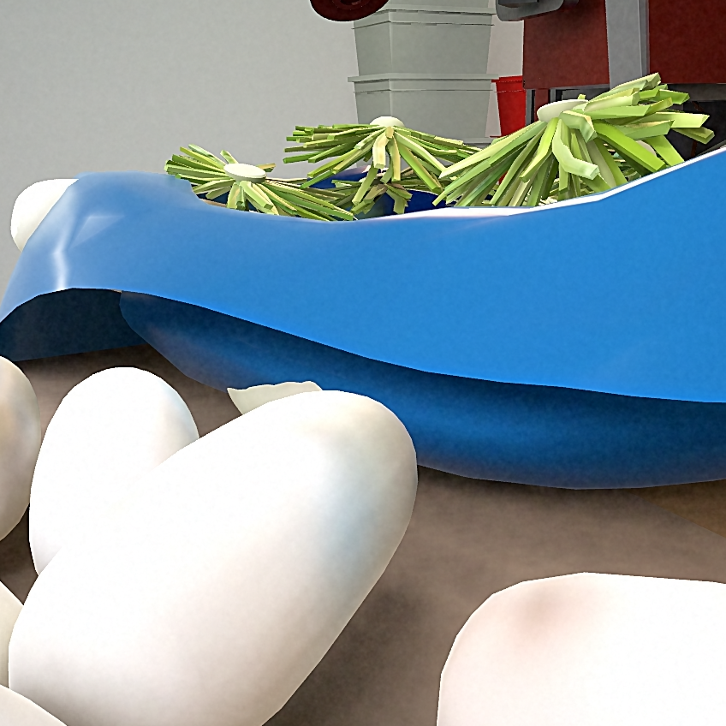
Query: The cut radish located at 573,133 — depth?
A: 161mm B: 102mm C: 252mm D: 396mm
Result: D: 396mm
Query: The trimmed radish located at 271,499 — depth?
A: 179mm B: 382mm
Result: A: 179mm
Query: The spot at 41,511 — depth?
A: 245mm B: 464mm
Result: A: 245mm
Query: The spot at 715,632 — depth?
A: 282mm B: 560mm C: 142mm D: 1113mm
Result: C: 142mm
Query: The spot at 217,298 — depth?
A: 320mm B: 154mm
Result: A: 320mm
